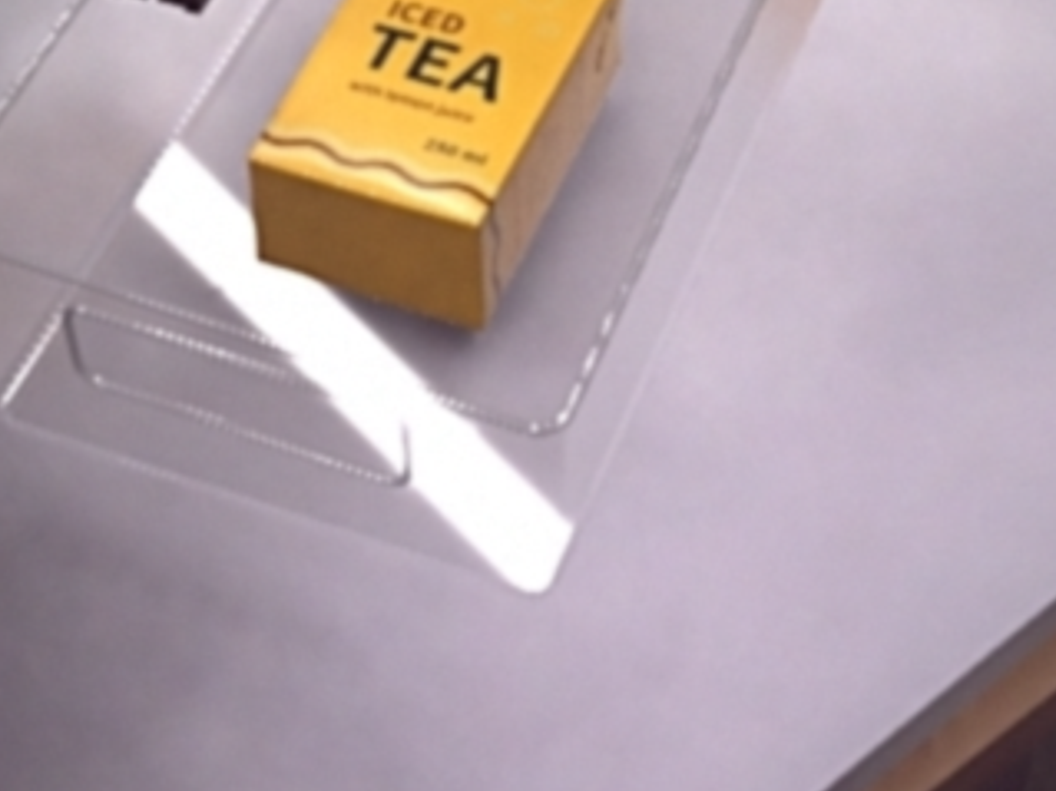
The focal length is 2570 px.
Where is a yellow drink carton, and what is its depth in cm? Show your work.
Location: (382, 150)
Edge pixels: (314, 46), (562, 176)
Span in pixels = √((562 − 314)² + (176 − 46)²) = 280 px
Physical span ≈ 7.2 cm
Depth = focal length × physical span ÷ span in pixels = 2570 × 7.2 ÷ 280 = 66.1 cm
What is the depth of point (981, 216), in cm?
67.6
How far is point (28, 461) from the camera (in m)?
0.63
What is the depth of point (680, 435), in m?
0.63
